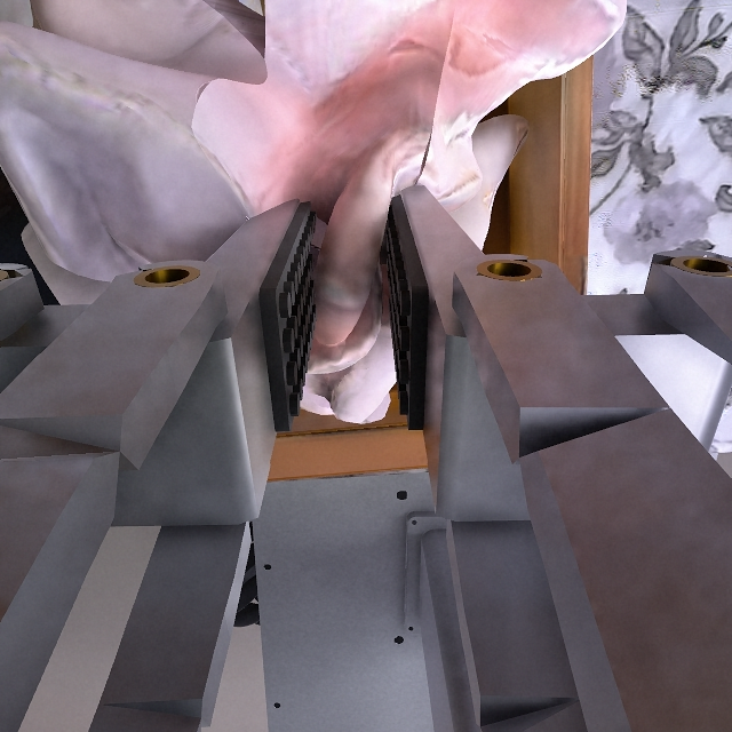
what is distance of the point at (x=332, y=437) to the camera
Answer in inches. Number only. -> 6.9
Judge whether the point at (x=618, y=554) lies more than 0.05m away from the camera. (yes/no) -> no
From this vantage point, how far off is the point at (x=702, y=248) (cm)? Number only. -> 42.1
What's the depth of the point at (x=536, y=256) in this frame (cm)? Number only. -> 21.4
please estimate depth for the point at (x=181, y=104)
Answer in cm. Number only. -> 8.5
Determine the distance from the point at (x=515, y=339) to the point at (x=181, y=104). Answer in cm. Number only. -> 7.3
